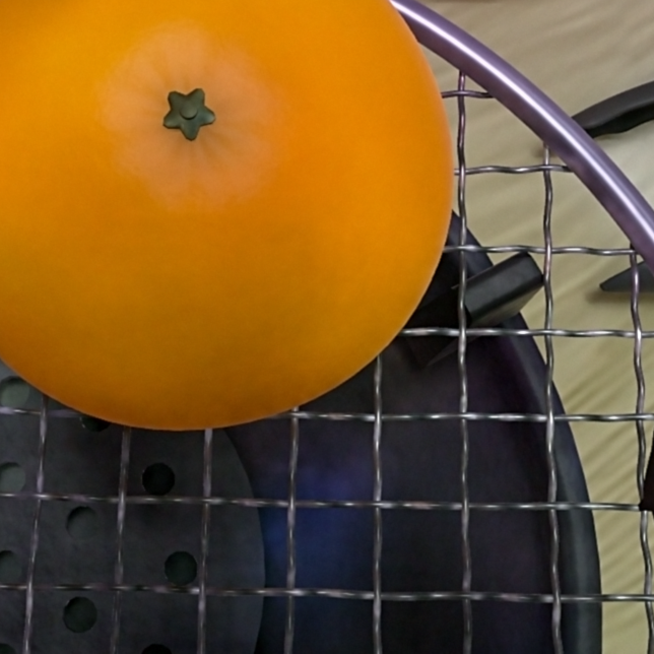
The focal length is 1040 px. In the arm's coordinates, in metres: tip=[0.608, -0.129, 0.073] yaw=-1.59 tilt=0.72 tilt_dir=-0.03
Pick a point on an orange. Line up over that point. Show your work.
Orange: at (83, 140)
Where the gripper would land: (172, 505)
Gap right in the image ≈ -0.011 m
Gap up in the image ≈ 0.036 m
Image right, in the arm's axes = (cos(yaw), sin(yaw)) = (cos(-1.59), sin(-1.59)) = (-0.019, -1.000)
Image up, in the arm's axes = (-sin(yaw), cos(yaw)) = (1.000, -0.019)
Move = gap right × image right + gap up × image up = -0.011 × (-0.019, -1.000) + 0.036 × (1.000, -0.019) = (0.036, 0.010) m
Target = tip + move = (0.608, -0.129) + (0.036, 0.010) = (0.644, -0.119) m
Distance to move = √(0.036² + 0.010²) = 0.037 m
Lined up before moving (within 0.02 m)? 0.037 ≥ 0.02, so no
